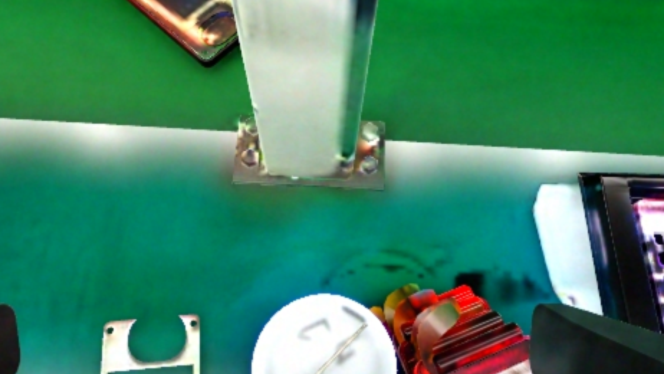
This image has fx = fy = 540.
- Work out how far the white pot @ (298, 347) is from the spot at pixel (467, 350). (in centimeters) Round it. Reply in plain English.
- Straight line: 8 cm.
- Which is the far one, the spot at pixel (460, 199) or the white pot @ (298, 347)? Reply in plain English.
- the spot at pixel (460, 199)
- Where along the depth axis is the spot at pixel (289, 348), counting from the camera (centimeters)? Round it. Reply in plain English.
- I'd estimate 25 cm.
